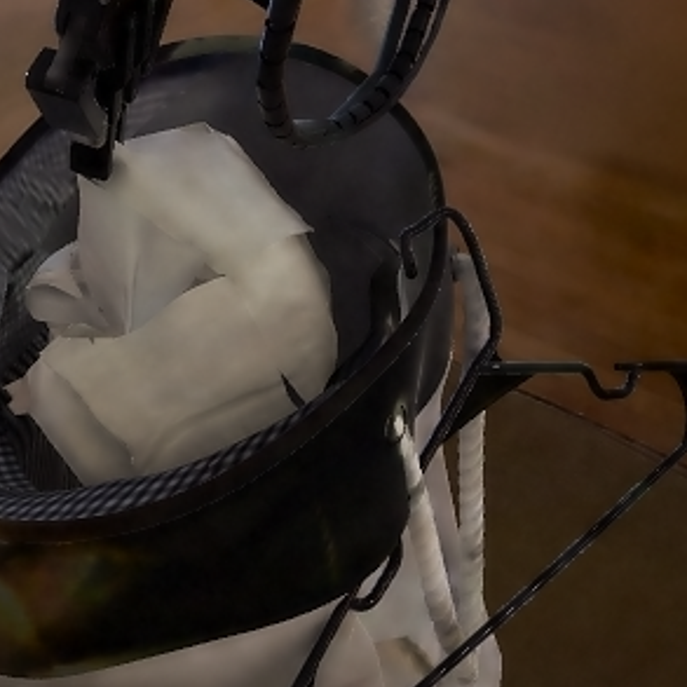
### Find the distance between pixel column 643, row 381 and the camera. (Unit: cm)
200 cm.

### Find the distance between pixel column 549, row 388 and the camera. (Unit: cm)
201 cm.

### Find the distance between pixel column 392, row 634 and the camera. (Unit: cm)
87 cm.

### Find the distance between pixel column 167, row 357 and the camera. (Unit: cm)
72 cm.

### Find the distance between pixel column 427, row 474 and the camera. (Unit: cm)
89 cm.

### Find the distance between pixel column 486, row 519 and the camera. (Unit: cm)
118 cm.

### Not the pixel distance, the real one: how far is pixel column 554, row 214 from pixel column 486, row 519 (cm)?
121 cm.

